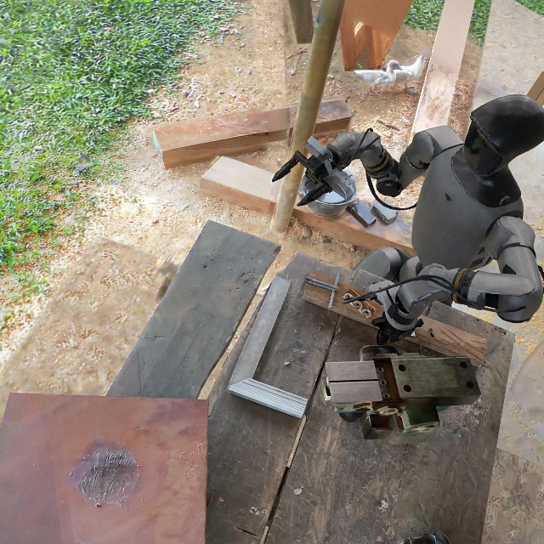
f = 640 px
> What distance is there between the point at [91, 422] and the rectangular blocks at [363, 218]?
65.4 in
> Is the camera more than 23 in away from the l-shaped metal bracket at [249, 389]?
Yes
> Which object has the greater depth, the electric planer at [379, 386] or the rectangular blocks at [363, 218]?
The rectangular blocks
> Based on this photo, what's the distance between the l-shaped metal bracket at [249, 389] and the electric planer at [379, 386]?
10.3 in
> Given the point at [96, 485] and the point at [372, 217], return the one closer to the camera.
The point at [96, 485]
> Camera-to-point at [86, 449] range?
42.4 in
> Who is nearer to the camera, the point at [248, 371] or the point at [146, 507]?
The point at [146, 507]
